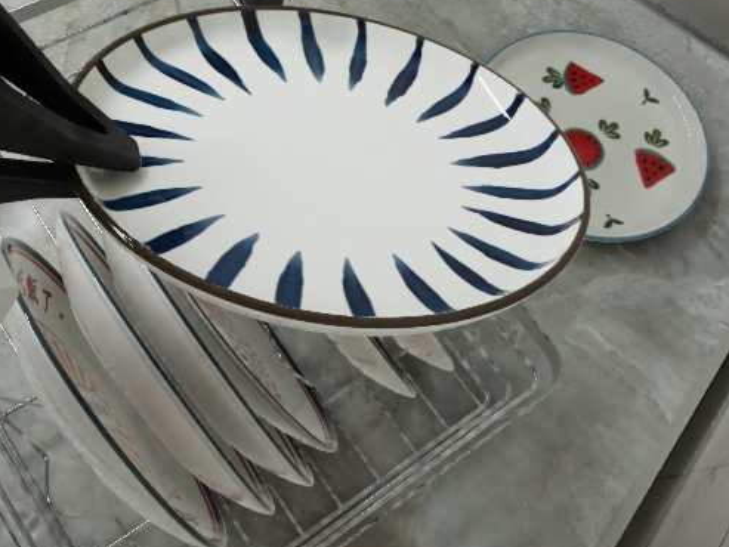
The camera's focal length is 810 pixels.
The dish rack located at (536, 336) appears at a camera distance of 490 millimetres.
Measured from the camera, the closer of the white patterned plate located at (225, 420) and the surface at (352, 5) is the white patterned plate located at (225, 420).
Looking through the camera, the surface at (587, 154) is about 677 millimetres away.
The surface at (200, 85) sits 342 millimetres from the camera.
Checking the surface at (632, 175) against the surface at (39, 274), the one with less depth is the surface at (39, 274).
Measured from the camera, the surface at (432, 104) is 368 millimetres away.
Looking through the camera, the surface at (663, 179) is about 676 millimetres away.
